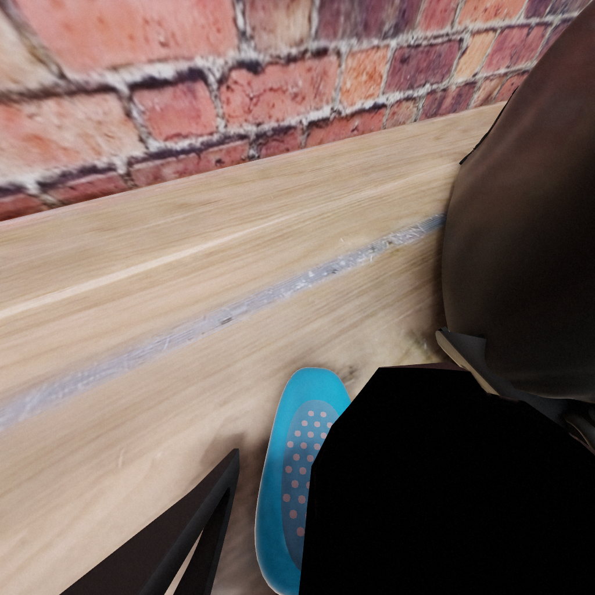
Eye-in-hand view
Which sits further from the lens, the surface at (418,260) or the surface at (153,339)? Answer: the surface at (418,260)
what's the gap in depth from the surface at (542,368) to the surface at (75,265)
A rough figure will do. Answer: approx. 13 centimeters
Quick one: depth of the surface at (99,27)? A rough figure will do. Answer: approx. 18 centimeters
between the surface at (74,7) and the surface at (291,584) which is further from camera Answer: the surface at (74,7)
